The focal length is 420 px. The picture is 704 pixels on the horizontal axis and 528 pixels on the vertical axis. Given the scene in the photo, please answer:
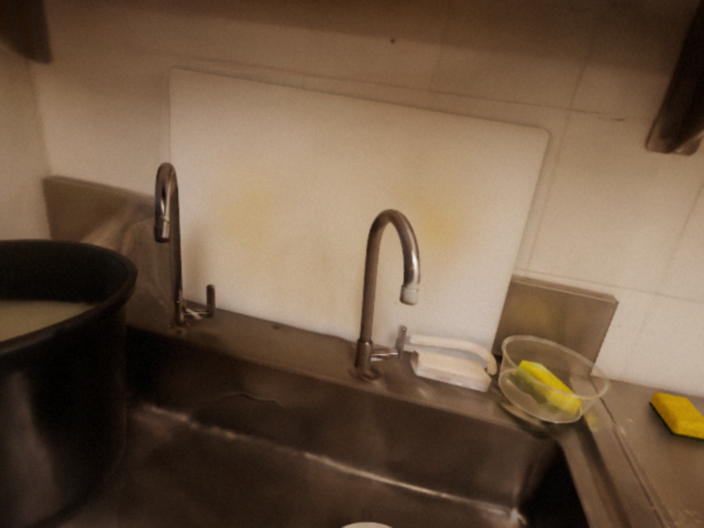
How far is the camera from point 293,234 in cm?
68.2

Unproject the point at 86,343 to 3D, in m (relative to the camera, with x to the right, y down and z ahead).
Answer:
(-0.302, 0.091, 0.479)

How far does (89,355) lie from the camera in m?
0.49

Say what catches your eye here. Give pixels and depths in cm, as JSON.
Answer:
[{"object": "steel tap spout", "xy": [164, 195], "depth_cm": 48.3}, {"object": "clear sponge tub", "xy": [513, 381], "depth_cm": 58.1}, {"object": "metal tap", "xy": [364, 350], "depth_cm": 62.5}, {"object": "yellow sponge", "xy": [675, 410], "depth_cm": 61.1}, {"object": "white scrub brush", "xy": [449, 371], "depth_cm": 63.5}]

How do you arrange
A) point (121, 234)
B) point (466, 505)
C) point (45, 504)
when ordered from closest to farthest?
point (45, 504), point (466, 505), point (121, 234)

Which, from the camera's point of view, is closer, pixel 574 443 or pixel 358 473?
pixel 574 443

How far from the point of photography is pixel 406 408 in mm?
603

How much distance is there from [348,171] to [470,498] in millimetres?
528

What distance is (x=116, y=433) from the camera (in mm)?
592

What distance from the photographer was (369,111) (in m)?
0.62

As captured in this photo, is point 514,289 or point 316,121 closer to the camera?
point 316,121

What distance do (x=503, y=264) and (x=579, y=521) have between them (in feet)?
1.11

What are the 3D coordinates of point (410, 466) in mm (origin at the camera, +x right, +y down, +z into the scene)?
(89, 308, 638)

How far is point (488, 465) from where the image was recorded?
61.2 cm

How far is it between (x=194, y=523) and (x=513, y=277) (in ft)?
1.91

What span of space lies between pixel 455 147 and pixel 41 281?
65.3cm

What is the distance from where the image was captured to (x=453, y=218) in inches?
25.18

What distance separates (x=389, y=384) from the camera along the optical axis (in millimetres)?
618
